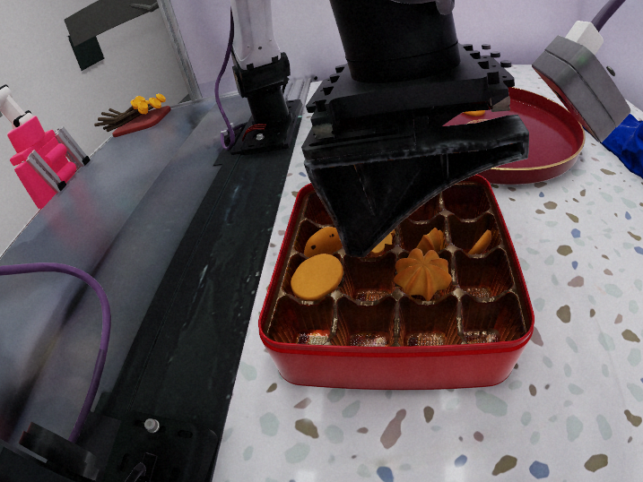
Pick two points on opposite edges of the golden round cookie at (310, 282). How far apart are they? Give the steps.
Actual span ~ 4.3 cm
Opposite edges: (297, 296), (336, 258)
Span in the image = sqrt((336 - 297)**2 + (296 - 258)**2) = 54 px
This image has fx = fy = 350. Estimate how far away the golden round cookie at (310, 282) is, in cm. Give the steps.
Distance = focal length * actual span / span in the image = 350 * 4.3 / 54 = 27.9 cm
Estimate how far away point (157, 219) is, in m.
0.465
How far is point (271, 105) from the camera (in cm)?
56.6
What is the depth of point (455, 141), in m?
0.133
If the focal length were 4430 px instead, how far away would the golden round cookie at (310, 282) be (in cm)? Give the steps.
Distance = focal length * actual span / span in the image = 4430 * 4.3 / 54 = 352.8 cm
